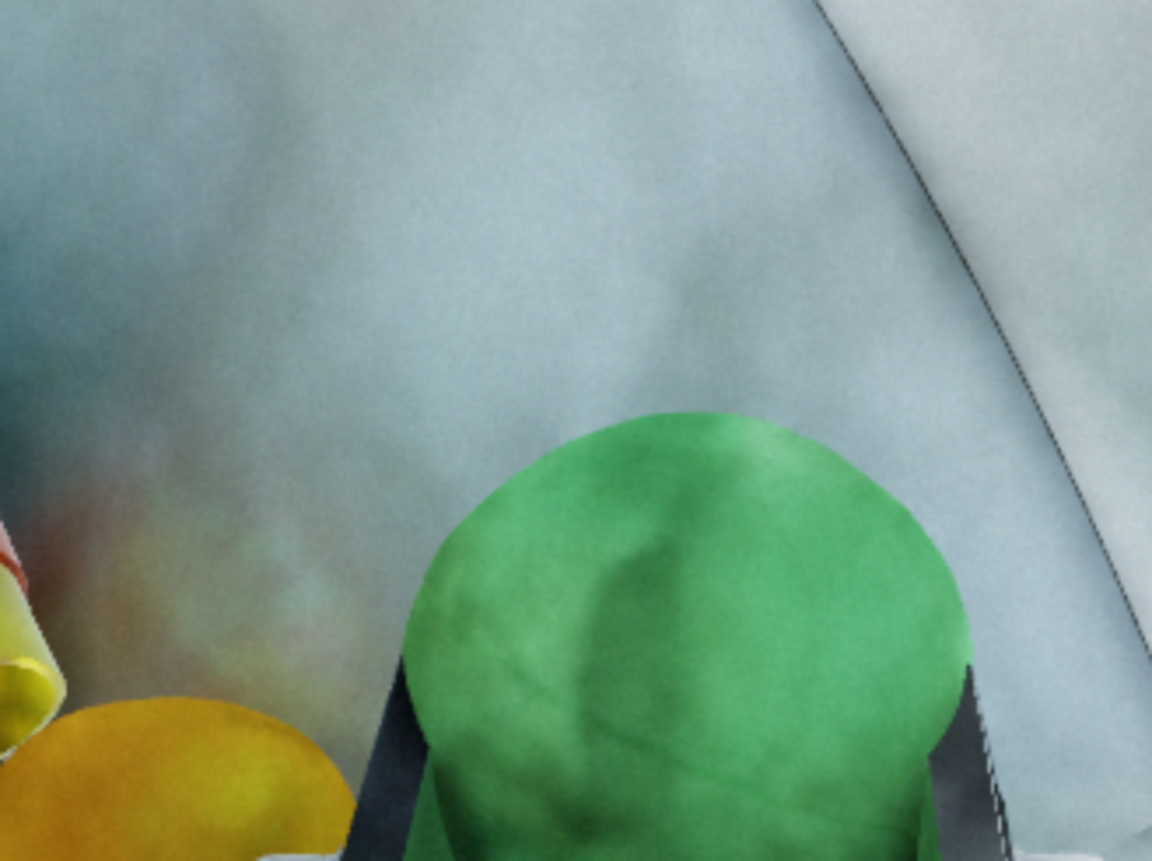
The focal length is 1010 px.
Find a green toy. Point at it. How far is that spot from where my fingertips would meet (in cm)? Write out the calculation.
Where the fingertips would meet: pixel (686, 657), depth ≈ 11.4 cm
Green toy: pixel (730, 600), depth ≈ 8.4 cm
Ahead = object depth - fingertip depth = 8.4 - 11.4 = -3.0 cm
Right of the fingertips ≈ 0.5 cm
Down from the fingertips ≈ -1.0 cm
Distance = √(ahead² + right² + down²) = √((-3.0)² + 0.5² + (-1.0)²) = 3.2 cm
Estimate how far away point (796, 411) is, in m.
0.153
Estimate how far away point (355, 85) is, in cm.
15.9
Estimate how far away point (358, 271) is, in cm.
15.8
